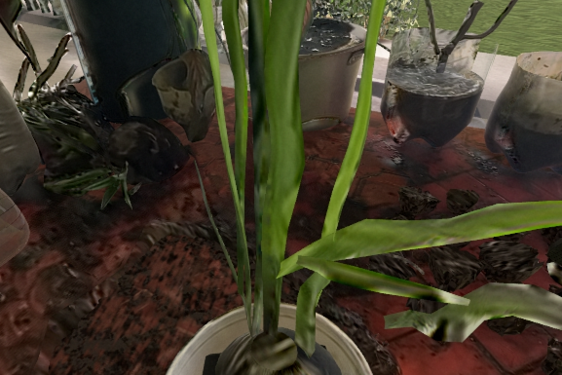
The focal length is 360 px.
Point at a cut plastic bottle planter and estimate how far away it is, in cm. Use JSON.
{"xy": [410, 108], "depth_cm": 40.6}
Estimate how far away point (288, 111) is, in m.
0.09
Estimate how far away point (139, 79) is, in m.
0.48
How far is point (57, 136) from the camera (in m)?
0.45
